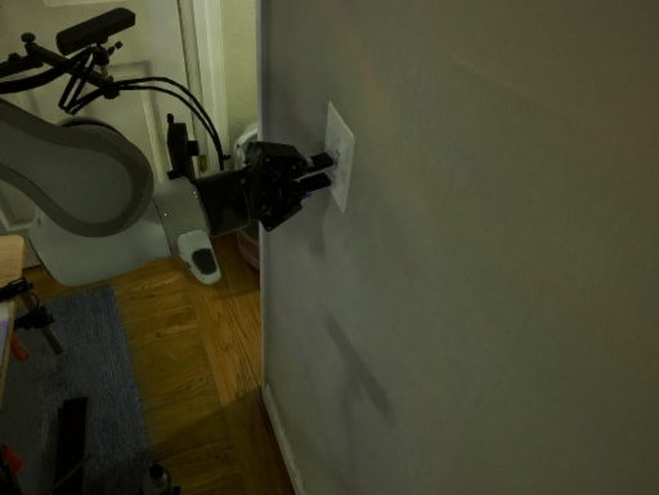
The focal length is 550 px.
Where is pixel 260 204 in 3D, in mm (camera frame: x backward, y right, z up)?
(-689, -86, 54)

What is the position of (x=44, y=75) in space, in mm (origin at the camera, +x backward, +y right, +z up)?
(-471, -244, 147)

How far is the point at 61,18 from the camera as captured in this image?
1.52m

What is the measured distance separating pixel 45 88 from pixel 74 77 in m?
1.26

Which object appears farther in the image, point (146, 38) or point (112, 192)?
point (146, 38)

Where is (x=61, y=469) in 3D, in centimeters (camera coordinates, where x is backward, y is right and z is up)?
(-158.4, -77.4, -64.0)

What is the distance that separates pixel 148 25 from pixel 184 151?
1.16 meters

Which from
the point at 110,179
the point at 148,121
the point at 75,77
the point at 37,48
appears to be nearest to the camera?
the point at 110,179

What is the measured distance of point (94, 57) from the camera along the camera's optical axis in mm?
545

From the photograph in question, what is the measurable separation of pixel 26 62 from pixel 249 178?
0.88m

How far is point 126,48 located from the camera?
1.65 m

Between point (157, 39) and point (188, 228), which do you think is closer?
point (188, 228)

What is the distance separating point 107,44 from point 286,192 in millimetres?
1213

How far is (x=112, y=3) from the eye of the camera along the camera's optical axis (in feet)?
5.07

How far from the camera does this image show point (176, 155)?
2.181 ft

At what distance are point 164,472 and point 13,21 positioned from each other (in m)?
1.43

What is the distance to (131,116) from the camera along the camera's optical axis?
182.6 centimetres

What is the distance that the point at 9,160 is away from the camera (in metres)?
0.46

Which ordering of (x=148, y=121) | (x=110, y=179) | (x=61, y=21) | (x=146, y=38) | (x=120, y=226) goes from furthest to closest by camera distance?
(x=148, y=121) → (x=146, y=38) → (x=61, y=21) → (x=120, y=226) → (x=110, y=179)

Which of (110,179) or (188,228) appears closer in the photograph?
(110,179)

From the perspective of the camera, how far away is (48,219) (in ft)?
1.90

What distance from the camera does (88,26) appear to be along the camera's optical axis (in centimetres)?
104.4

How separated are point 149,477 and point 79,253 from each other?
0.814 ft
